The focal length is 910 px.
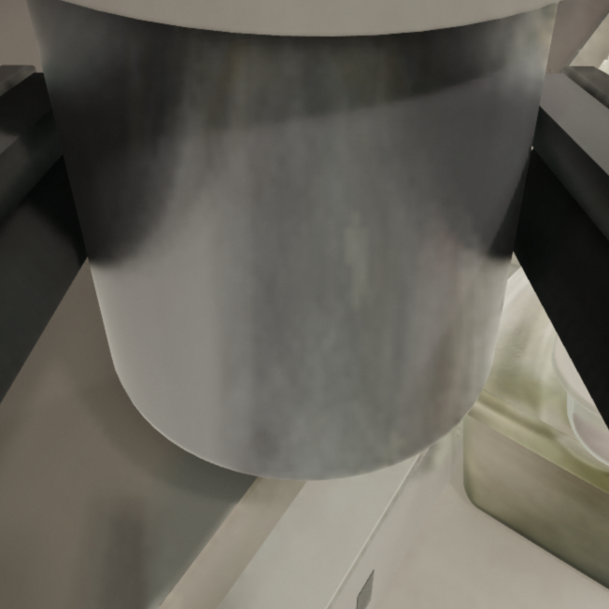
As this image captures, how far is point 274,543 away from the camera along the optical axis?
1.406 feet

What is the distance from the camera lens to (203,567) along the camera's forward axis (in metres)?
0.13

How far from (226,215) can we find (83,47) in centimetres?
1.9

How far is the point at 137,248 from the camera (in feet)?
0.31

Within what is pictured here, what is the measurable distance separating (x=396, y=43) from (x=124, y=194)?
31mm

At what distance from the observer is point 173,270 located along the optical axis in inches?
3.72

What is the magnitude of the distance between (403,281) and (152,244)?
0.085ft

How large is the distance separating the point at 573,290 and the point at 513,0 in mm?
36

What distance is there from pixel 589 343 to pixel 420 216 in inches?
0.80

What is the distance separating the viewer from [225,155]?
82 millimetres

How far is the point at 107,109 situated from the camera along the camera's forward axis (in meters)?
0.09

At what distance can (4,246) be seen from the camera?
0.10 m

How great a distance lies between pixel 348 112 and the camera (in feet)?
0.26

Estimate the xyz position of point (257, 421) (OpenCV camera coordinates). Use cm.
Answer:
(-0.5, 1.4, 10.6)

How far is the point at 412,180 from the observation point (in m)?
0.09

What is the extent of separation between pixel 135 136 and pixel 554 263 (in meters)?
0.05

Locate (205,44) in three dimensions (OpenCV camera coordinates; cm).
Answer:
(-0.8, -2.1, 7.6)

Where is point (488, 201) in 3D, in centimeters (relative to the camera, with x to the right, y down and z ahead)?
(1.9, -1.1, 9.5)
